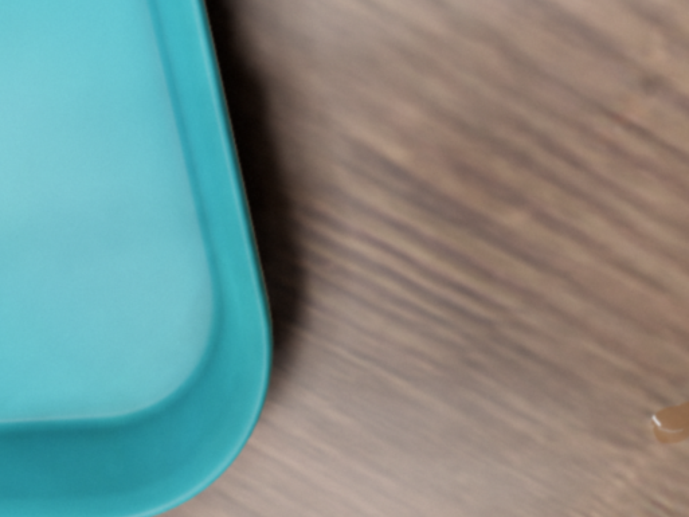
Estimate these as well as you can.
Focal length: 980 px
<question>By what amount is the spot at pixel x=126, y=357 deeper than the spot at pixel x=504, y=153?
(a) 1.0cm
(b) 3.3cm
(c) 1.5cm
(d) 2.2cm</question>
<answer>(b) 3.3cm</answer>
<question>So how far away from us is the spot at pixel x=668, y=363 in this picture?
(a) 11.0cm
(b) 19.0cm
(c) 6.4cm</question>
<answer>(b) 19.0cm</answer>
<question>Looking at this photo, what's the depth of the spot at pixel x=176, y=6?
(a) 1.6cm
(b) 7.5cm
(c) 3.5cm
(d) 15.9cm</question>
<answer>(d) 15.9cm</answer>
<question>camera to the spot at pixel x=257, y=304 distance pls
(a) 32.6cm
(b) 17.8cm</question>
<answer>(b) 17.8cm</answer>
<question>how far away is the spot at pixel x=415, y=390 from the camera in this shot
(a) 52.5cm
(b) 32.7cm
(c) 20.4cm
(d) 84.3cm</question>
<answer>(c) 20.4cm</answer>
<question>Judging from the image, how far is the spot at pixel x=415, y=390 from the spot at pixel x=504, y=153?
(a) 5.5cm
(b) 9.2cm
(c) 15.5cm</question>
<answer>(a) 5.5cm</answer>
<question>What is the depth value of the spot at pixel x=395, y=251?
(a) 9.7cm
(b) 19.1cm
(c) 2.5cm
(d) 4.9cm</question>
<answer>(b) 19.1cm</answer>
